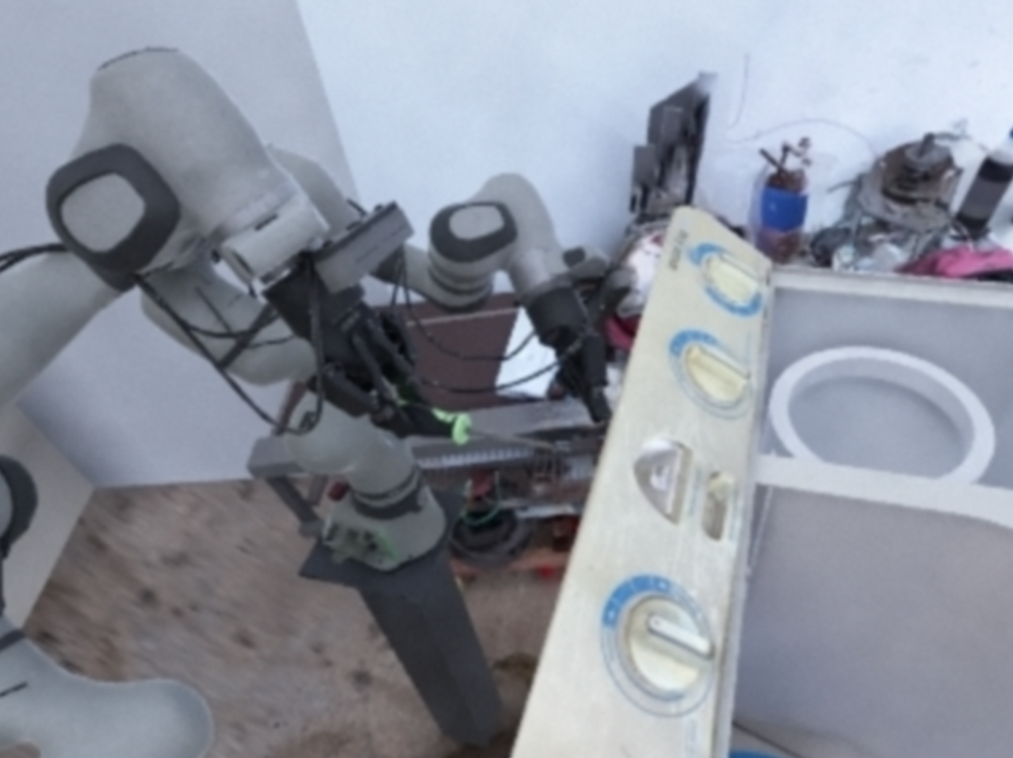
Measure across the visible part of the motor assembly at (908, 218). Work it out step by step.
True size ≈ 26.3 cm
Opposite edges: (899, 146), (914, 259)
Size in pixels = sqrt((914 - 899)^2 + (259 - 146)^2) = 114 px
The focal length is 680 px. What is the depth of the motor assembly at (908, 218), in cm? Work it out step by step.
Depth = focal length * true size / size in pixels = 680 * 26.3 / 114 = 156.9 cm
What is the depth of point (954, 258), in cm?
153.3
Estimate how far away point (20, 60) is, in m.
1.50
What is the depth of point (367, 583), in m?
1.19
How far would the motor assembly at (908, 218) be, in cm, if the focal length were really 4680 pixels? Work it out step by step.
Depth = focal length * true size / size in pixels = 4680 * 26.3 / 114 = 1079.7 cm
